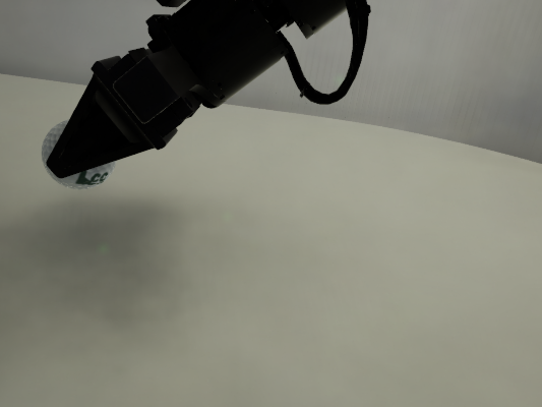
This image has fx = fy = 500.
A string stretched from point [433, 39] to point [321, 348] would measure 656 mm.
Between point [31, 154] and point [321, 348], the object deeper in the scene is point [31, 154].
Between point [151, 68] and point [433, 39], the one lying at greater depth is point [433, 39].
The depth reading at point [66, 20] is 734 mm.
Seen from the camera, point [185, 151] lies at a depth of 532 mm.
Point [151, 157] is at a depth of 497 mm.
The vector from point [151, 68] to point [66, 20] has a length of 625 mm.
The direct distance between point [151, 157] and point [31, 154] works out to 108 mm.
